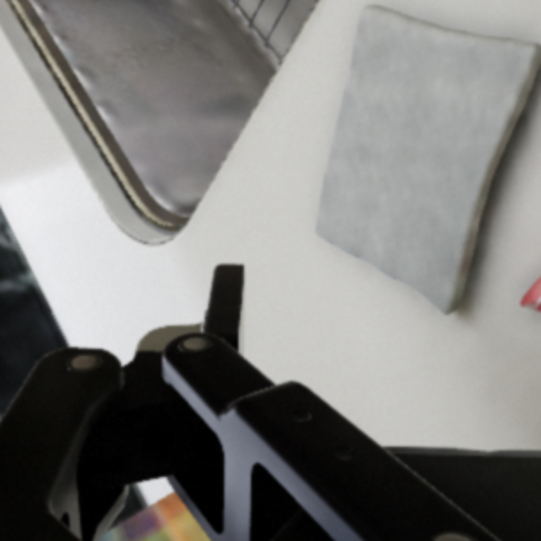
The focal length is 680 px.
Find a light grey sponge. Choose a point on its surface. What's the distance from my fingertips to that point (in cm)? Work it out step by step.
Where the fingertips would meet: pixel (389, 288), depth ~ 16.9 cm
Light grey sponge: pixel (444, 123), depth ~ 24.9 cm
Ahead = object depth - fingertip depth = 24.9 - 16.9 = 8.0 cm
Right of the fingertips ~ 3.8 cm
Down from the fingertips ~ -5.2 cm
Distance = sqrt(ahead**2 + right**2 + down**2) = sqrt(8.0**2 + 3.8**2 + (-5.2)**2) = 10.3 cm
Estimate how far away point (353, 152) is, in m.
0.28
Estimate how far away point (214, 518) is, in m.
0.11
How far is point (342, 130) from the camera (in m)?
0.29
